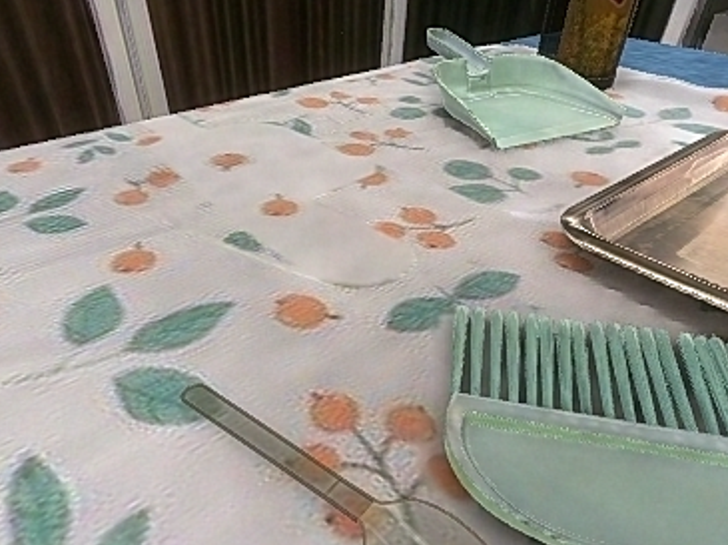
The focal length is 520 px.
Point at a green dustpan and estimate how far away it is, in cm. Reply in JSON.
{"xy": [541, 92], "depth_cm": 48.3}
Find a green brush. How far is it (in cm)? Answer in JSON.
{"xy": [645, 544], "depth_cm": 14.8}
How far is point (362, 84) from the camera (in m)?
0.518
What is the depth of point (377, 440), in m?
0.182
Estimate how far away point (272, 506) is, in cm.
16.2
